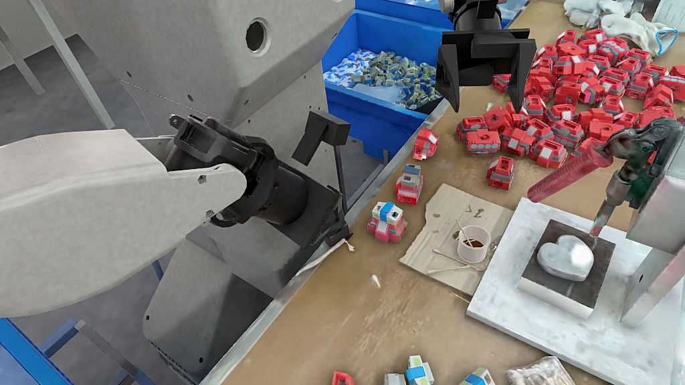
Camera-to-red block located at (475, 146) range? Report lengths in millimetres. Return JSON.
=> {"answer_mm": 671}
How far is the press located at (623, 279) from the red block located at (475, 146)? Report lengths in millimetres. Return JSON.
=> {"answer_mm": 274}
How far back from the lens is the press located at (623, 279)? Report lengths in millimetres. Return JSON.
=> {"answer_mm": 498}
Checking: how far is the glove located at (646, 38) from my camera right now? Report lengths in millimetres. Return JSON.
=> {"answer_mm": 836}
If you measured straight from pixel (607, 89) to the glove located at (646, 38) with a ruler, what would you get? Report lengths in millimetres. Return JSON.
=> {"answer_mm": 203}
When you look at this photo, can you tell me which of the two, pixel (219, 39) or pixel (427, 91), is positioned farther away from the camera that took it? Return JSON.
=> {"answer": "pixel (427, 91)"}
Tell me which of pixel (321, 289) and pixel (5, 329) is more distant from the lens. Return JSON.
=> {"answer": "pixel (5, 329)"}
